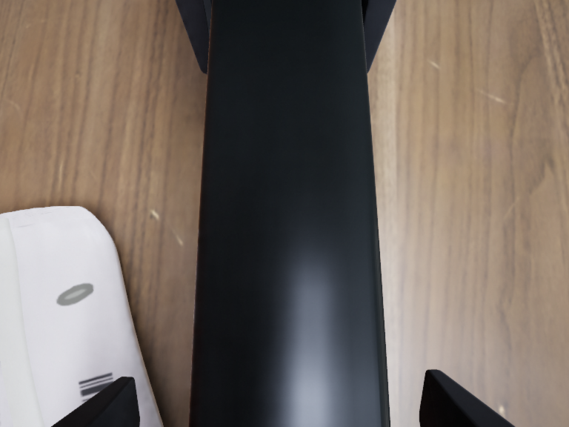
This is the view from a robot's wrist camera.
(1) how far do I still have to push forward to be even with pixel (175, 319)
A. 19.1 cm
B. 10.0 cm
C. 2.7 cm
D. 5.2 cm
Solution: B. 10.0 cm
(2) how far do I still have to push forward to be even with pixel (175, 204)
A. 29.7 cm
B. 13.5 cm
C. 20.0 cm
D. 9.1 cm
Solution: B. 13.5 cm
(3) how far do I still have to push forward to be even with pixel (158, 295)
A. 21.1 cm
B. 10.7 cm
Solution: B. 10.7 cm
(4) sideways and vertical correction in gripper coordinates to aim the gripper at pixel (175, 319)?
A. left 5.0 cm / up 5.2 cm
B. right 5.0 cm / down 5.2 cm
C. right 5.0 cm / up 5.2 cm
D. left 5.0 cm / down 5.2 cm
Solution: D. left 5.0 cm / down 5.2 cm
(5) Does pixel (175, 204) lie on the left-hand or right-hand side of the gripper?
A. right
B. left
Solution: B. left
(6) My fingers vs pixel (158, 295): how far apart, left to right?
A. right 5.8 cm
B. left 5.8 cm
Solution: B. left 5.8 cm
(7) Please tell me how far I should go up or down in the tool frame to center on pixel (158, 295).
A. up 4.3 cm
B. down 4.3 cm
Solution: B. down 4.3 cm
